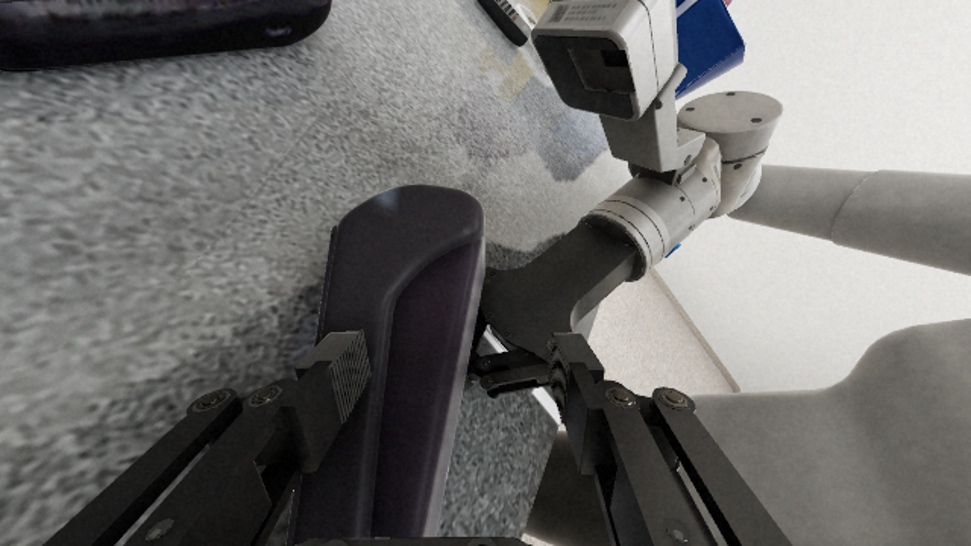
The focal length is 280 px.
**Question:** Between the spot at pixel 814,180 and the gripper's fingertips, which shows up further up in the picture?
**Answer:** The spot at pixel 814,180 is further up in the picture.

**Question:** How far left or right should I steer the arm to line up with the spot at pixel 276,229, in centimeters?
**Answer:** About 10.2 centimeters left.

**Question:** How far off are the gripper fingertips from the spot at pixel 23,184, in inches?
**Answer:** roughly 6.7 inches

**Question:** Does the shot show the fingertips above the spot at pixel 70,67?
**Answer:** No.

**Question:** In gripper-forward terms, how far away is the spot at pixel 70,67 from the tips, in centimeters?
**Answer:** 7.0 centimeters ahead.

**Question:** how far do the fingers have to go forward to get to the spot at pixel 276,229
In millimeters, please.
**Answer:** Around 75 millimeters forward.

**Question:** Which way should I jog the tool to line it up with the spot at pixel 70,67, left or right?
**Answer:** Confirmed: left.

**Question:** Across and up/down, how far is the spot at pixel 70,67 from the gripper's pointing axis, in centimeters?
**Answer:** The gripper should go 17.0 centimeters left and 9.4 centimeters up.

